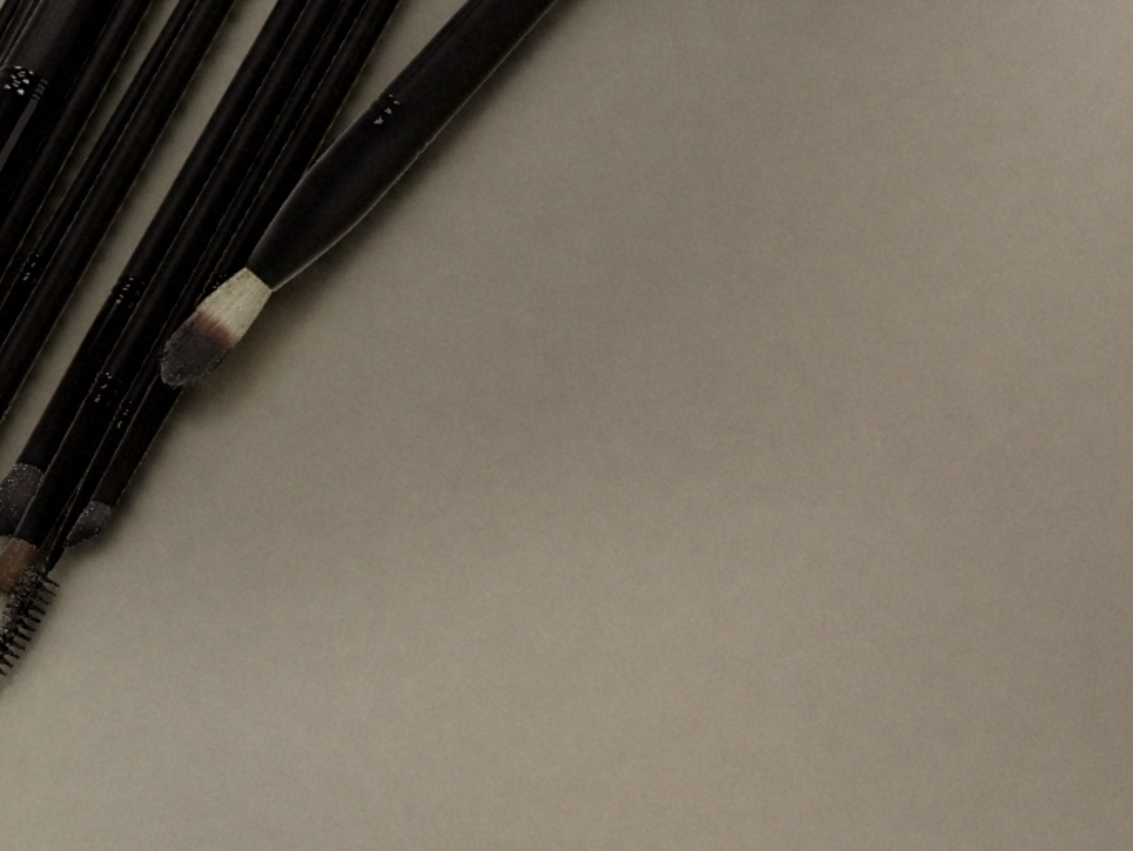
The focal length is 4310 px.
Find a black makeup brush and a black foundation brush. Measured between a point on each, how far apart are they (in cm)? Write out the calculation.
Black makeup brush: pixel (32, 195), depth ≈ 86.0 cm
Black foundation brush: pixel (368, 139), depth ≈ 79.7 cm
Gap in the image plane ≈ 6.7 cm
Depth gap = 86.0 − 79.7 = 6.3 cm
Distance = √(gap in the image plane² + depth gap²) = √(6.7² + 6.3²) = 9.2 cm
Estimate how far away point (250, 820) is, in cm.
73.8
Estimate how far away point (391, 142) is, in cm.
79.7
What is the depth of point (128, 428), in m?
0.804
